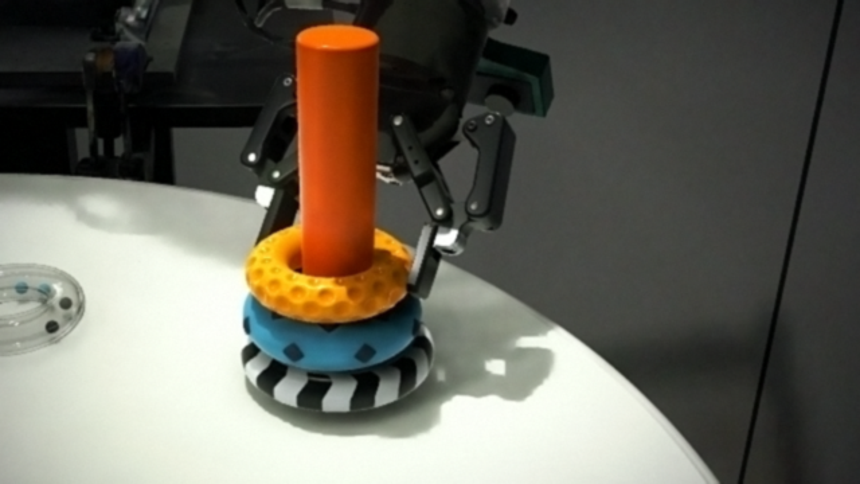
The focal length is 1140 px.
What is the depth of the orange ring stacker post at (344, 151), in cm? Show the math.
True span ~ 3.9 cm
Edge pixels: (298, 151), (375, 151)
Apparent span = 375 - 298 = 77 px
Depth = focal length * true span / apparent span = 1140 * 3.9 / 77 = 57.7 cm
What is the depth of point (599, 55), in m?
1.938
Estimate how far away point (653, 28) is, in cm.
185.1
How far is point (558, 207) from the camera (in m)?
2.104
